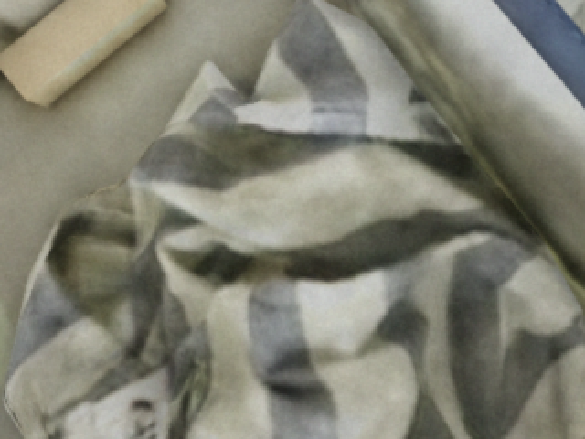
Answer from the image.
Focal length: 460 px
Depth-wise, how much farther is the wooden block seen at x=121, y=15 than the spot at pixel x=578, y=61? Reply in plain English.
The depth of the wooden block seen at x=121, y=15 exceeds that of the spot at pixel x=578, y=61 by 11.1cm.
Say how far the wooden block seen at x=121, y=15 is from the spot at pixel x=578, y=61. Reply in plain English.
Measured point to point, the wooden block seen at x=121, y=15 and the spot at pixel x=578, y=61 are 18.6cm apart.
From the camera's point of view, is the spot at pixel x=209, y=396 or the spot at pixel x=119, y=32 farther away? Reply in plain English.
Comparing how far the spot at pixel x=119, y=32 and the spot at pixel x=209, y=396 are from the camera, the farther is the spot at pixel x=119, y=32.
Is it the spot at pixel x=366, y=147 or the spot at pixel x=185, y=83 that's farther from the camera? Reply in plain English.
Out of the spot at pixel x=366, y=147 and the spot at pixel x=185, y=83, the one further from the camera is the spot at pixel x=185, y=83.
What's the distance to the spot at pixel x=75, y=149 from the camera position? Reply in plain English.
Judging by eye, the spot at pixel x=75, y=149 is 22.3cm from the camera.
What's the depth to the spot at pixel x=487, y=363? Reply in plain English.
The camera sees the spot at pixel x=487, y=363 at a depth of 17.7cm.
